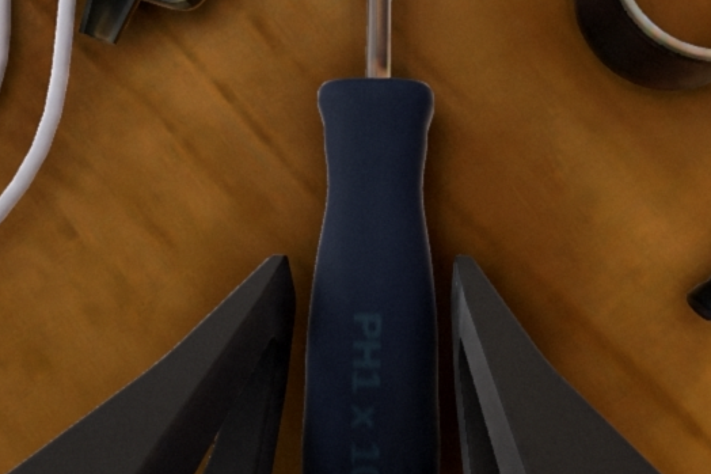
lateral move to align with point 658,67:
Right 2 inches.
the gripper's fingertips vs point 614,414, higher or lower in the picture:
Higher.
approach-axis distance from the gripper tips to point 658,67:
1 inch.
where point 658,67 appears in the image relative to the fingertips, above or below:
Above.
